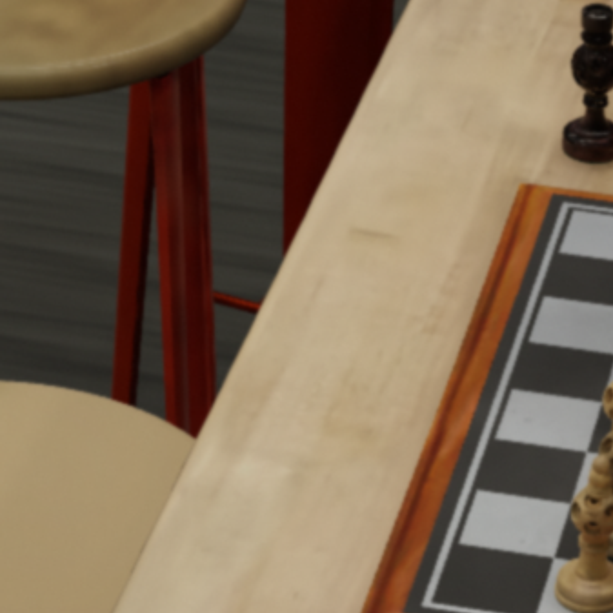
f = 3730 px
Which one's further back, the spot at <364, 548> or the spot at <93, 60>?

spot at <93, 60>

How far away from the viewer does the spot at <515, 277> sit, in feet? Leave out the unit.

5.6

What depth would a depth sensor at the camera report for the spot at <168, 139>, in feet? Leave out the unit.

8.6

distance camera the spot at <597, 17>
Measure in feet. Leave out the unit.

5.9

